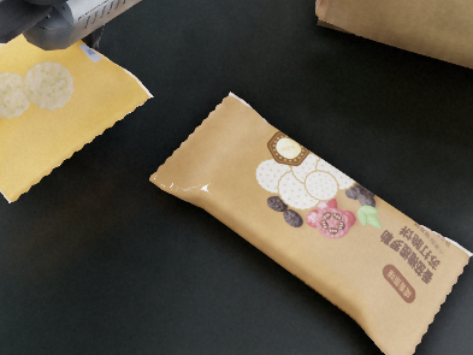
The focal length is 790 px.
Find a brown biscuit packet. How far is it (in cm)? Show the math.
Location: (372, 273)
Edge pixels: (184, 140), (439, 310)
Size in pixels = √((439 - 184)² + (310 - 140)²) = 306 px
Real size ≈ 13.8 cm
Depth = focal length · real size / size in pixels = 790 · 13.8 / 306 = 35.6 cm
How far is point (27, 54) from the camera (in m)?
0.348
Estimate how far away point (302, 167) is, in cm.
37.5
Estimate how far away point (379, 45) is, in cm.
44.6
